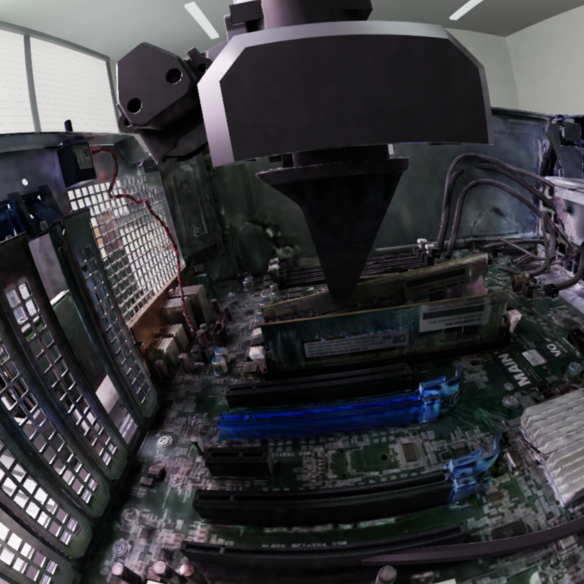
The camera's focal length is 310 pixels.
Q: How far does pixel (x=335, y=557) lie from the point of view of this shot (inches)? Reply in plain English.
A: Approximately 2.6in.
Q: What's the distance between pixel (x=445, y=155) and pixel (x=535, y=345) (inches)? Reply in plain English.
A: roughly 8.0in
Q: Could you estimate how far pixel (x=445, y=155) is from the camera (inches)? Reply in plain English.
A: 10.4in.
